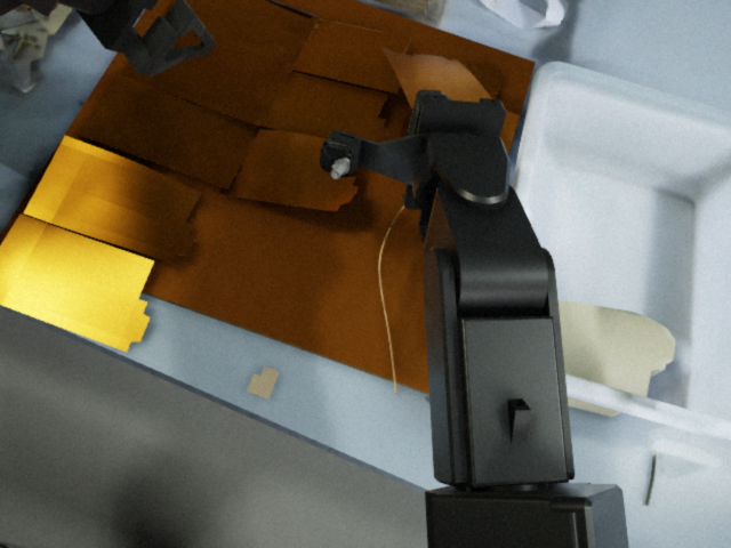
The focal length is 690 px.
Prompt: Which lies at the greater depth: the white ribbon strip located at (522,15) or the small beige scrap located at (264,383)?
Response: The white ribbon strip

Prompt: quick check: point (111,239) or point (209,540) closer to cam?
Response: Point (111,239)

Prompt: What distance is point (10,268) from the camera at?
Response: ~24.0 inches

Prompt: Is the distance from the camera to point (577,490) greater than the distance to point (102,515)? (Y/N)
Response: N

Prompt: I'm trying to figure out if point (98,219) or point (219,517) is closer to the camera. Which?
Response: Point (98,219)

